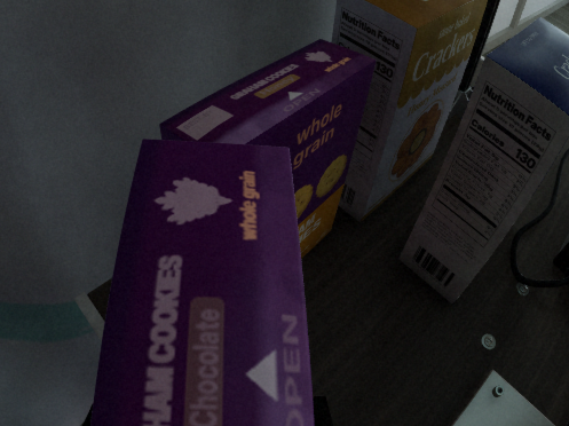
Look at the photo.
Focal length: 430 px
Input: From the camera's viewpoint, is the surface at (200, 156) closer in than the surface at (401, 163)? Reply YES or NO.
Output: YES
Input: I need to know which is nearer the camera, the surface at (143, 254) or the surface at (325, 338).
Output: the surface at (143, 254)
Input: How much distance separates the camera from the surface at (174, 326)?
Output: 3.4 inches
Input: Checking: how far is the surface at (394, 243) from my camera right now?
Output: 15.8 inches
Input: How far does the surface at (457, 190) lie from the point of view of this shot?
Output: 11.7 inches
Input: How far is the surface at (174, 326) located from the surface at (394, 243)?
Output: 13.4 inches
